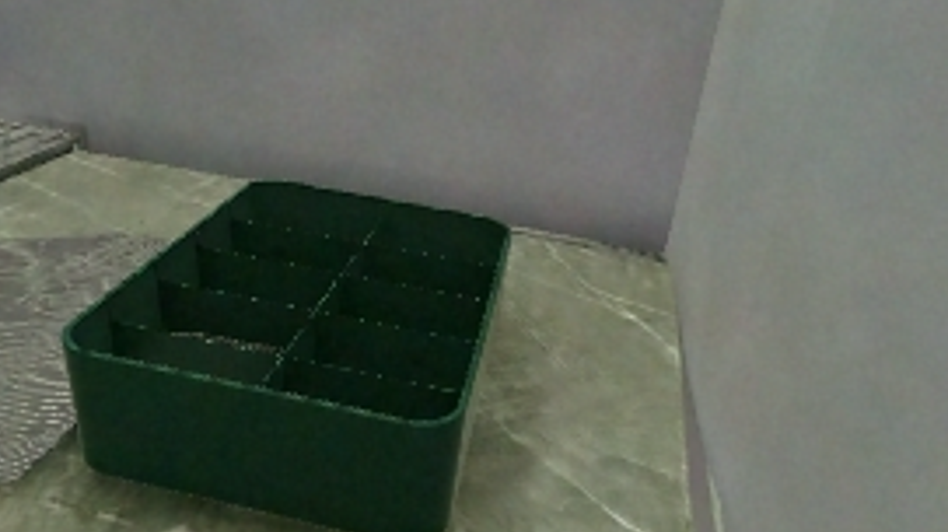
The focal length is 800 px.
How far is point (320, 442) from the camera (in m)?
0.43
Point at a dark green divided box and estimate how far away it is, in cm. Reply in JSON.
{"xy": [418, 313], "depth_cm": 59.9}
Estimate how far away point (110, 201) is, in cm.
83.5
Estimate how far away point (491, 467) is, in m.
0.52
